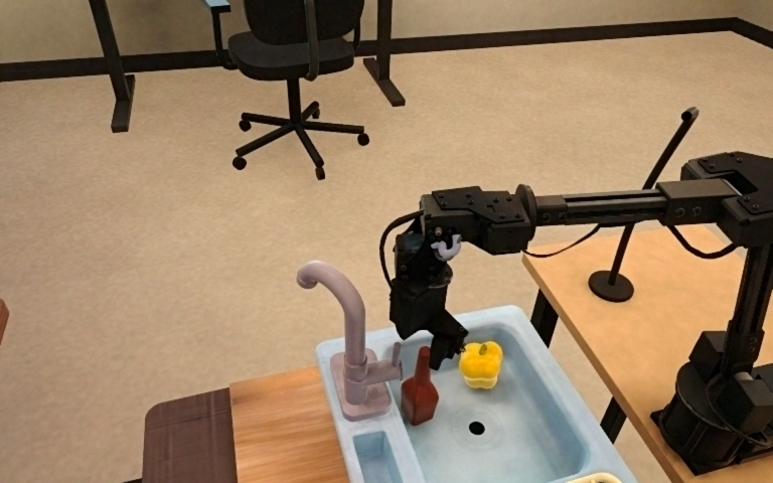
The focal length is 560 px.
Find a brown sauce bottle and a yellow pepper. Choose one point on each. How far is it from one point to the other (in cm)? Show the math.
Brown sauce bottle: at (418, 396), depth: about 61.9 cm
Yellow pepper: at (472, 364), depth: about 65.3 cm
Offset across the image: about 7.1 cm
Depth offset = 65.3 - 61.9 = 3.4 cm
Distance = sqrt(offset across the image^2 + depth offset^2) = sqrt(7.1^2 + 3.4^2) = 7.9 cm
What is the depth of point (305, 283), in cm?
55.5
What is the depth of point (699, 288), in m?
0.940
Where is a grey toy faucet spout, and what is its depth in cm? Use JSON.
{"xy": [308, 275], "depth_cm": 54.1}
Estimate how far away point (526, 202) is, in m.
0.470
